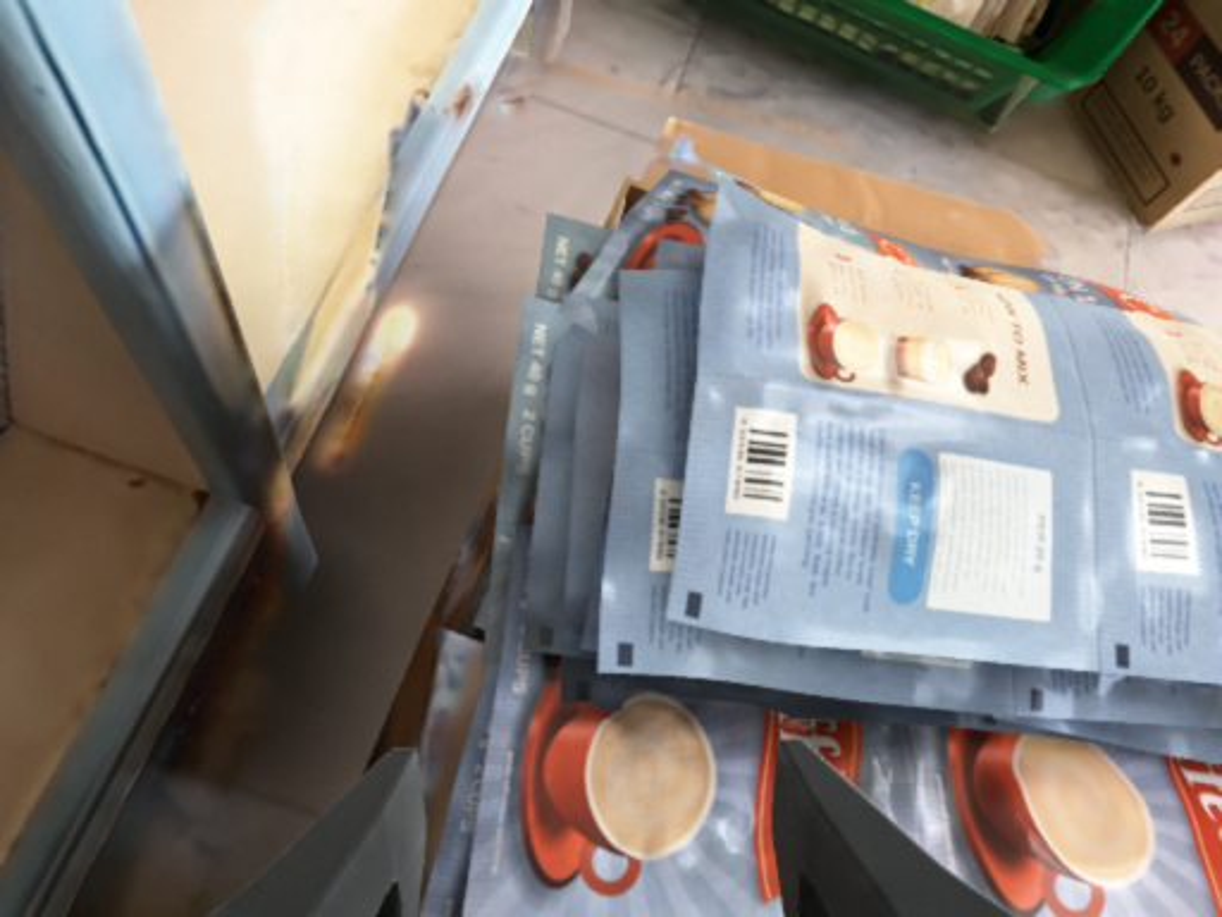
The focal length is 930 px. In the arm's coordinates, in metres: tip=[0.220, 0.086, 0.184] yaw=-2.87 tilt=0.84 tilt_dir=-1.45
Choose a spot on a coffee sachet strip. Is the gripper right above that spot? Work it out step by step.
Coffee sachet strip: at (948, 407)
Going straight down, the gripper lands at: (509, 827)
Error right in the picture ≈ 0.125 m
Error up in the picture ≈ 0.112 m
Picture right, in the arm's axes = (cos(yaw), sin(yaw)) = (cos(-2.87), sin(-2.87)) = (-0.963, -0.268)
Picture up, in the arm's axes = (-sin(yaw), cos(yaw)) = (0.268, -0.963)
Move = error right × picture right + error up × picture up = 0.125 × (-0.963, -0.268) + 0.112 × (0.268, -0.963) = (-0.090, -0.141) m
Target = tip + move = (0.220, 0.086) + (-0.090, -0.141) = (0.130, -0.055) m
Distance to move = √((-0.090)² + (-0.141)²) = 0.167 m
Lined up (within 0.02 m)? 0.167 ≥ 0.02, so no
